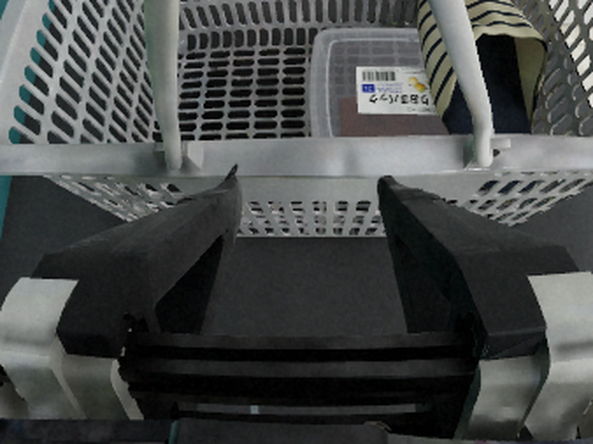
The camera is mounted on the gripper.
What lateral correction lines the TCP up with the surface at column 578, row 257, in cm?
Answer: About 27.9 cm right.
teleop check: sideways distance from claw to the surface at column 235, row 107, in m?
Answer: Close to 0.085 m left.
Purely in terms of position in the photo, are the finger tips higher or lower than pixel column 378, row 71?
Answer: In the photo, the finger tips appear lower than pixel column 378, row 71.
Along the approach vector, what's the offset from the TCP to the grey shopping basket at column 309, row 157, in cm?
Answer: The grey shopping basket at column 309, row 157 is 7.8 cm ahead.
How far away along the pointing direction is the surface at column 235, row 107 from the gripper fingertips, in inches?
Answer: Approximately 14.2 in.
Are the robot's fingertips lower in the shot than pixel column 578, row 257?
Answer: No.
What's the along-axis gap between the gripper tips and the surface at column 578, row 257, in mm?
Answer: Estimated 219 mm.
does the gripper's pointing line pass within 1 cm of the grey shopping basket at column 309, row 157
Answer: no
